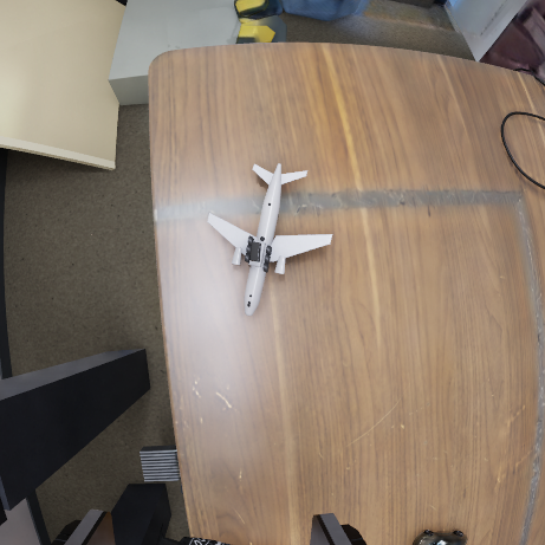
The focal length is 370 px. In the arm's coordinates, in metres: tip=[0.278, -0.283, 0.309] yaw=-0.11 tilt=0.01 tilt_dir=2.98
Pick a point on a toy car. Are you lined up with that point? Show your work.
Toy car: at (453, 542)
Going straight down, the gripper lands at: (223, 398)
Offset right in the image ≈ 0.277 m
Offset up in the image ≈ -0.207 m
Image right, in the arm's axes = (cos(yaw), sin(yaw)) = (cos(-0.11), sin(-0.11)) = (0.994, -0.110)
Image up, in the arm's axes = (-sin(yaw), cos(yaw)) = (0.110, 0.994)
Move = offset right * image right + offset up * image up = 0.277 * (0.994, -0.110) + (-0.207) * (0.110, 0.994) = (0.253, -0.236) m
New position = tip + move = (0.278, -0.283) + (0.253, -0.236) = (0.531, -0.519) m
Length of the move = sqrt(0.253^2 + (-0.236)^2) = 0.346 m
Lined up (within 0.02 m)? 0.346 >= 0.02, so no
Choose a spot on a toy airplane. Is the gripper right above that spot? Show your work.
Toy airplane: at (285, 244)
Going straight down, the gripper lands at: (223, 398)
Offset right in the image ≈ 0.058 m
Offset up in the image ≈ 0.146 m
Image right, in the arm's axes = (cos(yaw), sin(yaw)) = (cos(-0.11), sin(-0.11)) = (0.994, -0.110)
Image up, in the arm's axes = (-sin(yaw), cos(yaw)) = (0.110, 0.994)
Move = offset right * image right + offset up * image up = 0.058 * (0.994, -0.110) + 0.146 * (0.110, 0.994) = (0.074, 0.139) m
New position = tip + move = (0.278, -0.283) + (0.074, 0.139) = (0.352, -0.144) m
Length of the move = sqrt(0.074^2 + 0.139^2) = 0.157 m
Lined up (within 0.02 m)? 0.157 >= 0.02, so no
